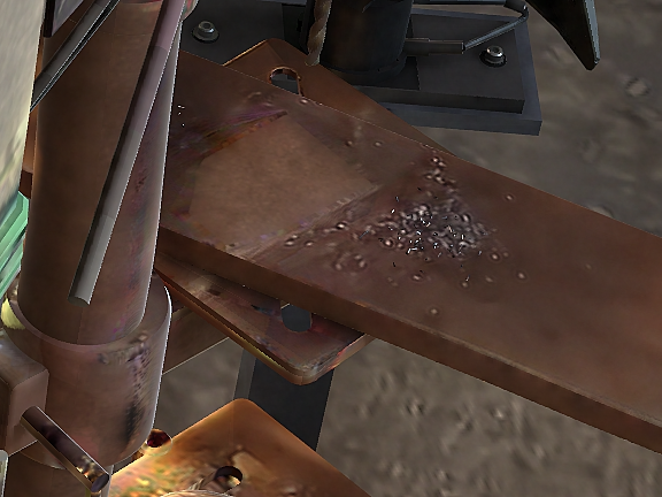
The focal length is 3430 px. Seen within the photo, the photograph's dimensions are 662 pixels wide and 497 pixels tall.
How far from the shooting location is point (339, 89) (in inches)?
72.96

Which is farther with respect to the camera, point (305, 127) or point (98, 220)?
point (305, 127)

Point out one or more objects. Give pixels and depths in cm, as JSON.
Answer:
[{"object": "long brown plank", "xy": [502, 264], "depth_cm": 173.7}]

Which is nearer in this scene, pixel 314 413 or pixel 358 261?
pixel 358 261

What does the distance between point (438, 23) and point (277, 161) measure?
13.66 inches

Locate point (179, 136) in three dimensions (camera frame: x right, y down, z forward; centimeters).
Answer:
(-7.8, -5.8, 177.9)

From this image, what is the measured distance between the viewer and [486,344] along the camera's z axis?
169.1 cm

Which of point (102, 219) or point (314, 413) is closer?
point (102, 219)

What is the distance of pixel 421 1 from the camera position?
2.05 meters

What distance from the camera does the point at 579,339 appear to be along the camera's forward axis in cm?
170.2

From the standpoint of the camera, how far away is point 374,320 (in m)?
1.70

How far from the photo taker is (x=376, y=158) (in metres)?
1.78

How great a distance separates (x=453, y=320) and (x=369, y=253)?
0.06 metres

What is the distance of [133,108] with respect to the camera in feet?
4.27

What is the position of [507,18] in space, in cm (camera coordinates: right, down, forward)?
(10.9, -14.2, 212.6)

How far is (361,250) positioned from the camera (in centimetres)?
173.1

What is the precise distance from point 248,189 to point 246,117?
56 millimetres

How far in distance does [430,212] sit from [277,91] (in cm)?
11.7
